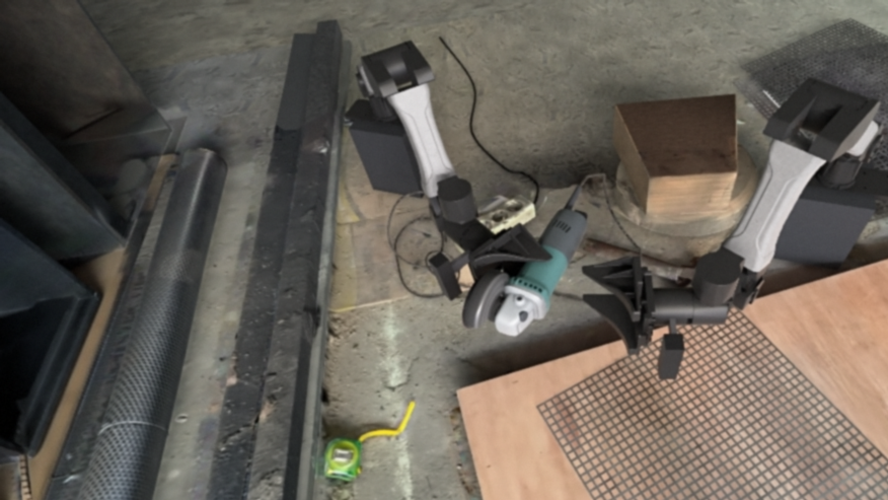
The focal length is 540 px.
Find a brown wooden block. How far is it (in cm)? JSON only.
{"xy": [712, 189], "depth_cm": 111.3}
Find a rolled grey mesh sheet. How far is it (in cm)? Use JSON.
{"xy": [157, 371], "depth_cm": 99.1}
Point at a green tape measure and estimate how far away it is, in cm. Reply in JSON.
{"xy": [349, 458], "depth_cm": 92.8}
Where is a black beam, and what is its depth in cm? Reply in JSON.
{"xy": [293, 362], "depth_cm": 98.4}
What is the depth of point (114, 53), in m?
1.393
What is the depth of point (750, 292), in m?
0.785
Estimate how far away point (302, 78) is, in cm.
160.3
